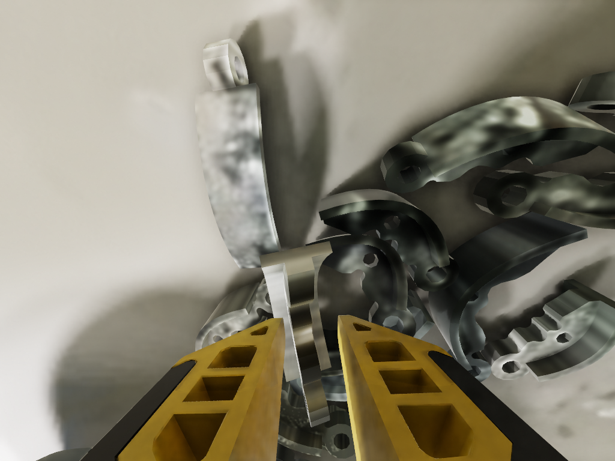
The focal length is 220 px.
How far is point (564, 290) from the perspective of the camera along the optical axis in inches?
3.98

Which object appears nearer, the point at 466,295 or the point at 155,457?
the point at 155,457

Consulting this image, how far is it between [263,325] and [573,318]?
12.5 cm

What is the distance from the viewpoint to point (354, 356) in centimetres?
6.3

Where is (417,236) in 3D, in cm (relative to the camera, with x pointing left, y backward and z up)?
(-4.2, -8.5, -0.2)

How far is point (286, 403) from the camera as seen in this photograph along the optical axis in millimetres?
108

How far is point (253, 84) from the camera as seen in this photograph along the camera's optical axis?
7.3cm

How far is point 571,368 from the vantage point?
92mm

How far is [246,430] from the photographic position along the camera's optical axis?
0.146ft

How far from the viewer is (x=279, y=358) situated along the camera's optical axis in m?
0.08

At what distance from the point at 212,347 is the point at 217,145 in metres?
0.07

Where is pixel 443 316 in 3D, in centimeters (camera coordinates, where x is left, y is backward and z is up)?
(-5.8, -9.5, -3.7)

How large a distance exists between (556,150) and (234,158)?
107mm

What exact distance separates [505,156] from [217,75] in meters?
0.10

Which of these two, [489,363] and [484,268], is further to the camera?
[489,363]

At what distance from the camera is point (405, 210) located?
7.5 centimetres

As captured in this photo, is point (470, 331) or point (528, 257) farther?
point (470, 331)

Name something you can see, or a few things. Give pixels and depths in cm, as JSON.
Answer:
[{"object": "curved metal casting", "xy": [576, 323], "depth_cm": 9.2}, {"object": "curved metal bracket", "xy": [291, 296], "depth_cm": 6.9}]
